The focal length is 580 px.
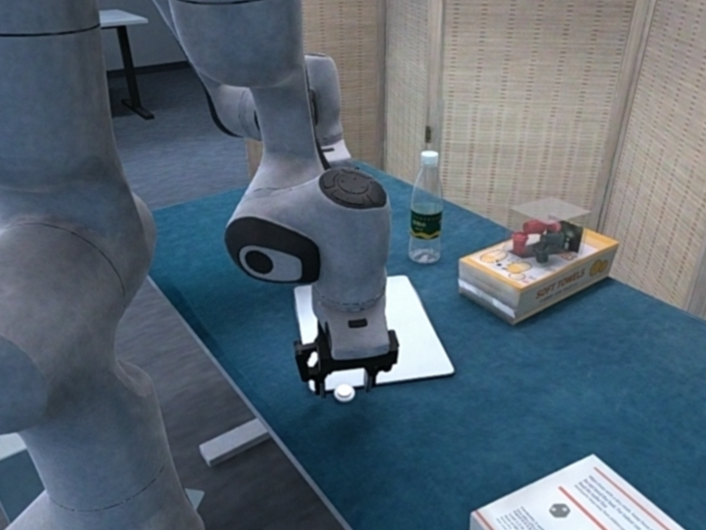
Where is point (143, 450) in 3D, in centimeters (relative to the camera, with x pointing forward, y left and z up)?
(50.4, 18.2, -16.1)

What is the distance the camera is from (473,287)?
3.347ft

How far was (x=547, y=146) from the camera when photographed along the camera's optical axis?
1590 millimetres

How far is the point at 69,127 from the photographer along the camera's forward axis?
0.355 metres

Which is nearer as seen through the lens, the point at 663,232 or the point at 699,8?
the point at 699,8

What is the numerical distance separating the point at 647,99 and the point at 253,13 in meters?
1.229

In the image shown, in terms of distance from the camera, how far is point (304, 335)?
0.952m

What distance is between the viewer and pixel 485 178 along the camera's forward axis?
1.674m

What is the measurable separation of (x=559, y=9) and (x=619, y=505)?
1.210 metres

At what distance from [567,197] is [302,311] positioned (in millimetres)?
982

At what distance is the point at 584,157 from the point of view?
62.32 inches

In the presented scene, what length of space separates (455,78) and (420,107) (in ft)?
0.512

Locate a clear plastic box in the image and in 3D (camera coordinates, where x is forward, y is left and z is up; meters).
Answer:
(555, 225), at (0.961, -0.334, 0.065)

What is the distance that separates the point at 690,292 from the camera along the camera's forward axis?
1.201 m

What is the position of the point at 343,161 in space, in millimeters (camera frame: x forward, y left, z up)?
(934, 15, 165)

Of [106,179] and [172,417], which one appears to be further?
[172,417]

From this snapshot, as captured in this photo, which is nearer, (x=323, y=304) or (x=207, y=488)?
(x=323, y=304)

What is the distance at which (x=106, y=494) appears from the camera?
1.623 ft

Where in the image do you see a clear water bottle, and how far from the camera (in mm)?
(421, 215), 1107 mm
